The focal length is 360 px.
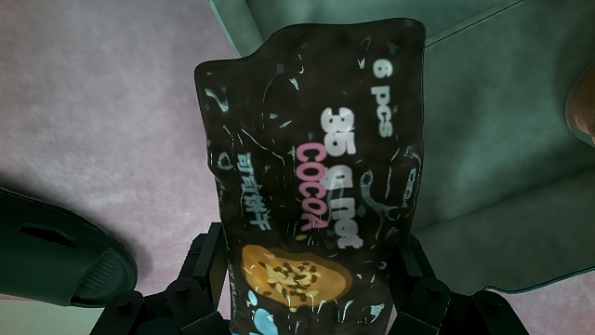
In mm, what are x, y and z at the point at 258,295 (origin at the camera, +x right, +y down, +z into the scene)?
(-19, 61, 171)

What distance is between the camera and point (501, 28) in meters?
0.268

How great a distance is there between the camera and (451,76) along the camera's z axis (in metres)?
0.285

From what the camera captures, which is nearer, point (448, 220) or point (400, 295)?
point (400, 295)

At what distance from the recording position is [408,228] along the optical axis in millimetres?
147

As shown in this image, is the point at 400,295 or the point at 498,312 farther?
the point at 400,295

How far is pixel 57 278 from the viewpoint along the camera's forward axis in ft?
1.075

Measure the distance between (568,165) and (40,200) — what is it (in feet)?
1.614

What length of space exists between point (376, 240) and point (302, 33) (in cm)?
8.5

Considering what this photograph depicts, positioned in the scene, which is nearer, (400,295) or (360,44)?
(360,44)

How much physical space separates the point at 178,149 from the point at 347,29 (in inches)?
9.42

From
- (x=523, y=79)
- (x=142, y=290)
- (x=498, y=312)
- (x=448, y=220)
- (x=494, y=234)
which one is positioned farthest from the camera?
(x=142, y=290)

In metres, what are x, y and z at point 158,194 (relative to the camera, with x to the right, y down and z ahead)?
(-0.134, 0.025, 0.342)

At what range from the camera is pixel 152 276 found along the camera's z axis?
15.39 inches

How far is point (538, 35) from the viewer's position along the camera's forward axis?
27.0 cm

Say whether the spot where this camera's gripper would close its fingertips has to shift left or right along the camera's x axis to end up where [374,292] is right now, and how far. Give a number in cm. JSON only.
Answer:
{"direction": "right", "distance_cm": 3.1}

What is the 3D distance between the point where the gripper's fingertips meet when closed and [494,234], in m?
0.219

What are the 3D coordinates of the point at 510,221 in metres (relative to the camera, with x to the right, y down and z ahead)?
(0.188, 0.048, 0.313)

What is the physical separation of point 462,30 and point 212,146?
139 mm

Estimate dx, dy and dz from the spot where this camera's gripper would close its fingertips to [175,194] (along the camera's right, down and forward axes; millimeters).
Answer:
(-121, -7, 168)

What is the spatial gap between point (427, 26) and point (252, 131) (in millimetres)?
111

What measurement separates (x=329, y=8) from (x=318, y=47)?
0.079m

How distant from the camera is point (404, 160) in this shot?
0.431 ft

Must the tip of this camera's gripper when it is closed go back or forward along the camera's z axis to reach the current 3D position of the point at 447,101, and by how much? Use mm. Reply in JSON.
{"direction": "forward", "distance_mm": 120}

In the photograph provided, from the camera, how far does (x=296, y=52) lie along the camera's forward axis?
119mm

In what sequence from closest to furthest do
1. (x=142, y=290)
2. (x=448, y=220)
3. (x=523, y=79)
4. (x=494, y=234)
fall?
(x=523, y=79)
(x=494, y=234)
(x=448, y=220)
(x=142, y=290)

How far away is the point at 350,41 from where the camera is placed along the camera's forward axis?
0.119 m
